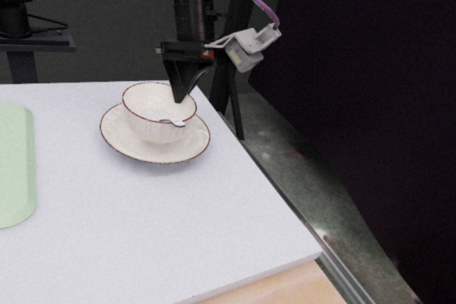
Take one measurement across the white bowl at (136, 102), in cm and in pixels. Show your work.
Real size ≈ 11.4 cm
Edge pixels: (122, 95), (189, 128)
Apparent size = √((189 − 122)² + (128 − 95)²) = 75 px
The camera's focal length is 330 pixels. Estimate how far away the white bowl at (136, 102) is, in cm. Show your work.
Distance from the camera = focal length × real size ÷ apparent size = 330 × 11.4 ÷ 75 = 50.2 cm
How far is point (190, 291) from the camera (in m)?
0.384
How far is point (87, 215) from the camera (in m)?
0.430
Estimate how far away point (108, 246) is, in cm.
40.4
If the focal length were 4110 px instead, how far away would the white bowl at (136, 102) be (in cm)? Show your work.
Distance from the camera = focal length × real size ÷ apparent size = 4110 × 11.4 ÷ 75 = 624.7 cm
